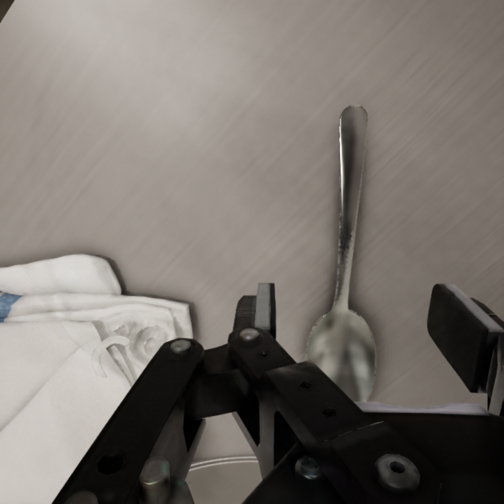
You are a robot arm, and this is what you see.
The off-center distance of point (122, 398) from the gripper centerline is four inches left.
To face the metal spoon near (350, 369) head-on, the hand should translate one inch right and three inches down.
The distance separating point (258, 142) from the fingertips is four inches.
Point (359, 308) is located three inches from the end effector's fingertips.
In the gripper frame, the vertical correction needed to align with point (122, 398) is three inches down.
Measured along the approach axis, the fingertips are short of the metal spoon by three inches.
